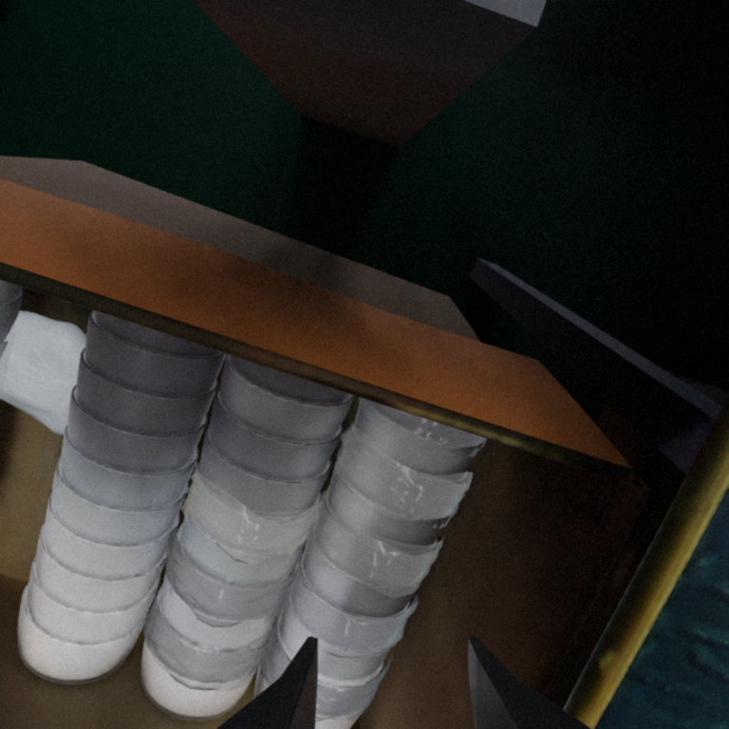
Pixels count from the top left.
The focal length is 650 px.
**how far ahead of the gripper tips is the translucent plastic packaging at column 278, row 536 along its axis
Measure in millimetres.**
373

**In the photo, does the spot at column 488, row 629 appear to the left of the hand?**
no

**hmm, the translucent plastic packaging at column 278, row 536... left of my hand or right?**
left

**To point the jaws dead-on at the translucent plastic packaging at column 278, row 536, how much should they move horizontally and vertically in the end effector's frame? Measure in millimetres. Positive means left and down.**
82, 47

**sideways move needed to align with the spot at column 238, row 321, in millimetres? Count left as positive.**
79

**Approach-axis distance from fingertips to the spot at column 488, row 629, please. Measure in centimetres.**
29.5

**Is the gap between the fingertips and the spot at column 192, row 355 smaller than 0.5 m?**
yes

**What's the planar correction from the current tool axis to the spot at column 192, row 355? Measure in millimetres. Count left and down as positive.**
148, -106

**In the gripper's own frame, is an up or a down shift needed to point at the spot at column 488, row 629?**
down

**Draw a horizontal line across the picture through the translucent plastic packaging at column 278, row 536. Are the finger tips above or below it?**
below

